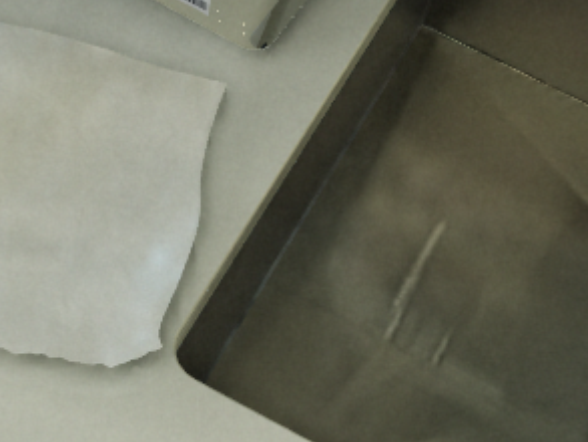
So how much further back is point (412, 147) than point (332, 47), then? About 18.6 centimetres
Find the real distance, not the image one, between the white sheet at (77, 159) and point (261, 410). About 20.8 centimetres
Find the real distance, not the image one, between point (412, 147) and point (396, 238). About 7.2 centimetres
